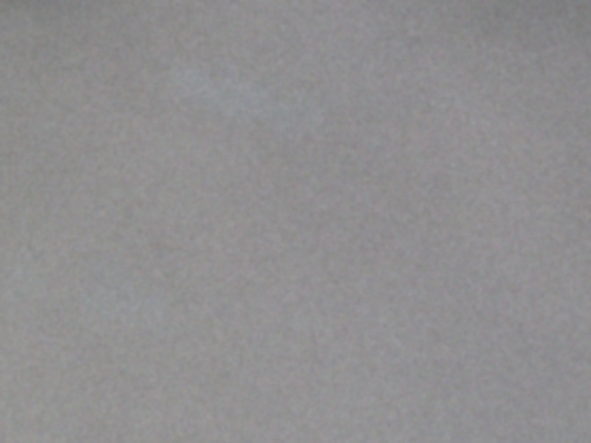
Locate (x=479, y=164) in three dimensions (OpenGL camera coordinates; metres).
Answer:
(0.100, 0.031, -0.818)

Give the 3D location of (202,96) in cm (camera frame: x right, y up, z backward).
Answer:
(-5.0, 6.7, -81.0)

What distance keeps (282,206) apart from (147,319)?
0.094 m

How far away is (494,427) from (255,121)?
0.204 m

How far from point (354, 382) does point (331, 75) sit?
173 millimetres

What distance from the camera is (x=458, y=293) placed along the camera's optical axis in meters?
0.788

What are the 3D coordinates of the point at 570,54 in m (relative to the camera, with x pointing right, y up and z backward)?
(0.155, 0.094, -0.852)

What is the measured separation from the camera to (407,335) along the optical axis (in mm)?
776

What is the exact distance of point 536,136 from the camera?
2.720 ft

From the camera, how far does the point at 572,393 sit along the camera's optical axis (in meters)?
0.777

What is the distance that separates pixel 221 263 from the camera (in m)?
0.776

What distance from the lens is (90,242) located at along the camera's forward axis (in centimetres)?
77.0

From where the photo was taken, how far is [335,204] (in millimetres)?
797

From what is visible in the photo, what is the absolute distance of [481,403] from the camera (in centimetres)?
76.8

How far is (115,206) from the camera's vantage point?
78.0cm
